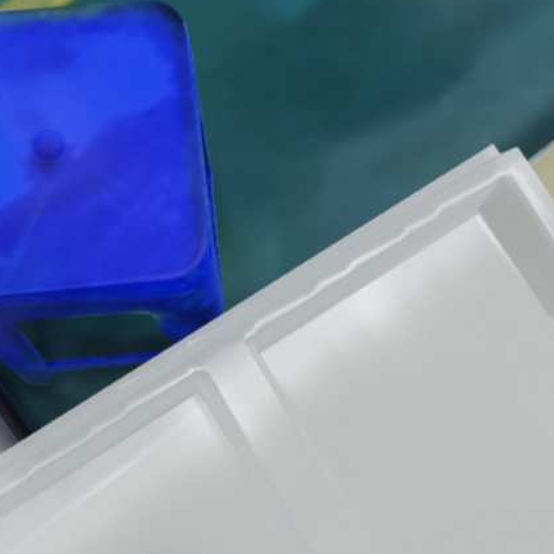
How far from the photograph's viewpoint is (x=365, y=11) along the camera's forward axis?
1.101 metres

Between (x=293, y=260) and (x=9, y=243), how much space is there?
59.3cm

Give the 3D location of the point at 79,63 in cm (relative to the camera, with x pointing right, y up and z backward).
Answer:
(-17.4, 18.5, -47.8)

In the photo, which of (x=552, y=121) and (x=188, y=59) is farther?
(x=552, y=121)

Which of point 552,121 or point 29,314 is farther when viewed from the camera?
point 552,121

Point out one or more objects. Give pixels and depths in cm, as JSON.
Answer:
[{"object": "blue stool", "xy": [72, 160], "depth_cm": 45.8}]

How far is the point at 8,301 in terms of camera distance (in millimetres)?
438

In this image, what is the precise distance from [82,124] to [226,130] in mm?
559

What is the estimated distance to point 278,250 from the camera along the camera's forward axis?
3.192 feet

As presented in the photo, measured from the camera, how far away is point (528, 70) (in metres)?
1.125

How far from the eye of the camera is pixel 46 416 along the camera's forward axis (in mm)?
842

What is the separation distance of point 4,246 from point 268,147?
647mm

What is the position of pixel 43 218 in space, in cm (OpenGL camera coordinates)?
(-19.6, 5.0, -44.3)

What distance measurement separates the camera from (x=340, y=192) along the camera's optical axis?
101.5 cm

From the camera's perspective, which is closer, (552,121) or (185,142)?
(185,142)

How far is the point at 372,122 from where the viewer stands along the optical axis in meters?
1.054

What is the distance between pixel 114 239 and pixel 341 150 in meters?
0.660

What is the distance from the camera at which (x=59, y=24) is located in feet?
1.586
